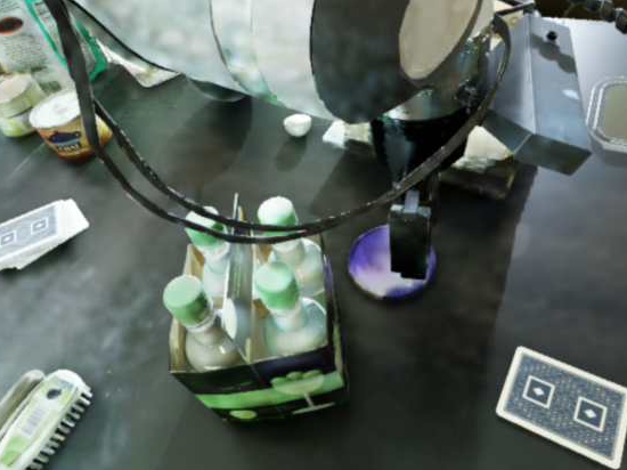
the single playing card @ x=592, y=408, width
A) 12.8 centimeters
B) 6.3 centimeters
Answer: B
How far from the camera would you say the single playing card @ x=592, y=408 is?
A) 57.9 centimeters
B) 38.0 centimeters
Answer: B
